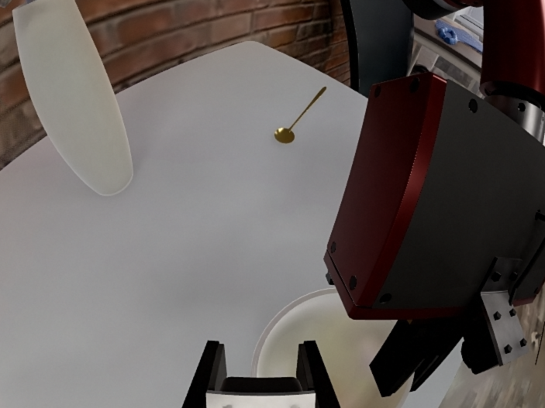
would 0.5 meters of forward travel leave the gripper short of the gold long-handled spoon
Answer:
Nope
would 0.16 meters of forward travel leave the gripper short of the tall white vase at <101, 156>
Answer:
Nope
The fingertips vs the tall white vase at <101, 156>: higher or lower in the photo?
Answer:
Lower
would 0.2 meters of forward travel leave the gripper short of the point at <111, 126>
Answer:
Nope
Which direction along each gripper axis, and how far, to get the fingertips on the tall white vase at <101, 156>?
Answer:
0.145 meters to the left, 0.123 meters up, 0.083 meters forward
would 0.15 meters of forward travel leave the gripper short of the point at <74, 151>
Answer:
Nope
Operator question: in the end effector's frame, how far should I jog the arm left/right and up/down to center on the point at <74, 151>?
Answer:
0.162 meters to the left, 0.128 meters up
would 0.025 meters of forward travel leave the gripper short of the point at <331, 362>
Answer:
Yep
